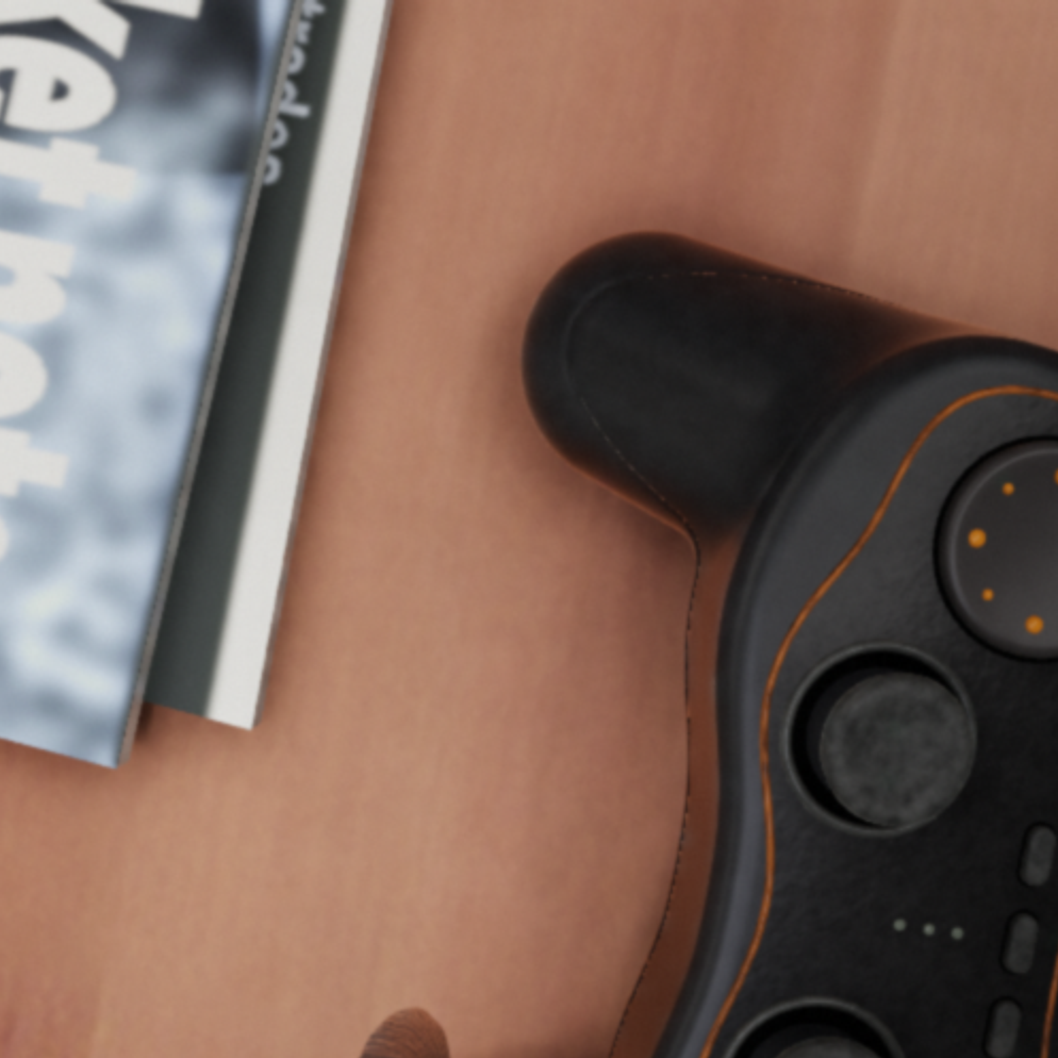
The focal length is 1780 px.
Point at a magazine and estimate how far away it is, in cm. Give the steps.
Location: (292, 235)
Edge pixels: (223, 345), (325, 366)
Apparent size = √((325 - 223)² + (366 - 345)²) = 104 px
Actual size ≈ 1.4 cm
Distance from the camera = focal length · actual size / apparent size = 1780 · 1.4 / 104 = 24.0 cm
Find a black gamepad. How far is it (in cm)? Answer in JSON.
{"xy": [927, 807], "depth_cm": 19.7}
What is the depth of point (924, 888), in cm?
20.6
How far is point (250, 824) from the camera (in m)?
0.257
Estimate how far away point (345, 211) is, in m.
0.243
